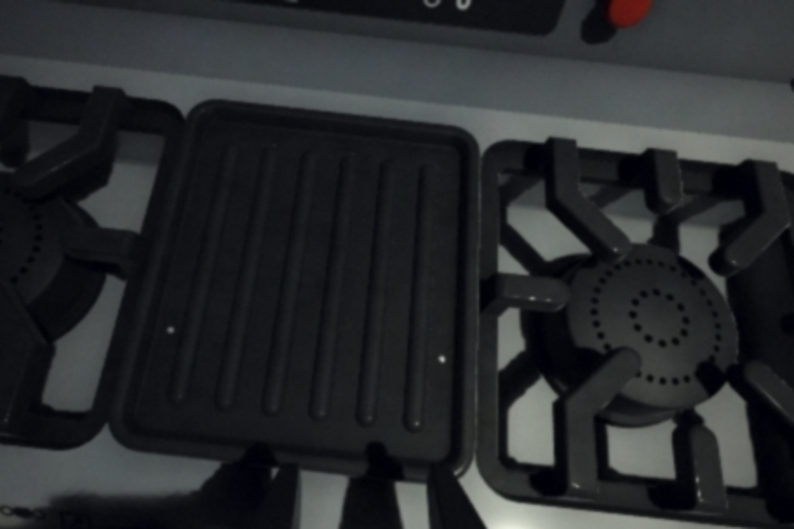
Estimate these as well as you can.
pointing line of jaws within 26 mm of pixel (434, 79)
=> No.
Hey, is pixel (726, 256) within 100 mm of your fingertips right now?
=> No.
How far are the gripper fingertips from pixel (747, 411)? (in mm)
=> 160 mm.
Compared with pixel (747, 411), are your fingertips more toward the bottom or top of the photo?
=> Bottom.
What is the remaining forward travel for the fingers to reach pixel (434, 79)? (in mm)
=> 138 mm.
